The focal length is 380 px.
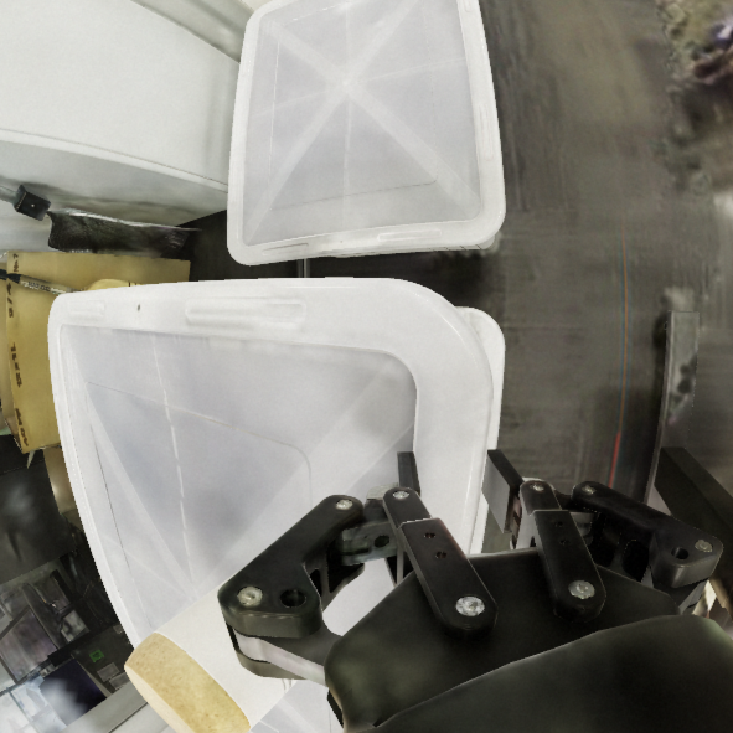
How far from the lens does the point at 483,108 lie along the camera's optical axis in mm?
407

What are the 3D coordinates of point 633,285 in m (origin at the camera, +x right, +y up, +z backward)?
(0.526, 0.160, -0.616)

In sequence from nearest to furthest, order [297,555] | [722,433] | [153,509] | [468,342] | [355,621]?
[297,555] < [468,342] < [355,621] < [153,509] < [722,433]

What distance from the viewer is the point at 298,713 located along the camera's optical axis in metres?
0.267

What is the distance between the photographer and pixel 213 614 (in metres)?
0.186

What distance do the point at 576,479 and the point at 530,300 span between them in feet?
1.297

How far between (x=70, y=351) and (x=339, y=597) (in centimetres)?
34.7

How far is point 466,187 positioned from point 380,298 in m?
0.374

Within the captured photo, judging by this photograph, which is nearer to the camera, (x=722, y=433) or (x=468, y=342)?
(x=468, y=342)

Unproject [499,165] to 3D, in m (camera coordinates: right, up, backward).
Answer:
(0.165, 0.253, -0.414)

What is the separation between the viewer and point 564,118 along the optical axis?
24.03 inches

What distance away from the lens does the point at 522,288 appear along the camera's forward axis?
71.2cm

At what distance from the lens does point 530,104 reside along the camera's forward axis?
2.080ft

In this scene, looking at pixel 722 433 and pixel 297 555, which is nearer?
pixel 297 555

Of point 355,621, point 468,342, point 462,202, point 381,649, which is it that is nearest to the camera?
point 381,649

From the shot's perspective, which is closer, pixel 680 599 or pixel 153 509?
pixel 680 599

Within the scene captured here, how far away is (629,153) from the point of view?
56.8 cm

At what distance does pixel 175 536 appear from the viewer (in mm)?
280

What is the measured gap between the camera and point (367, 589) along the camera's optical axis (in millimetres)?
191

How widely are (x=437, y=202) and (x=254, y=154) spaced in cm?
33.8

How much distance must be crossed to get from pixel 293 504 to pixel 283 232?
467 millimetres

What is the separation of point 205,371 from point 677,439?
0.780 m

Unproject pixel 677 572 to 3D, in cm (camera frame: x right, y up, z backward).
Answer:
(8.0, -5.4, -6.5)
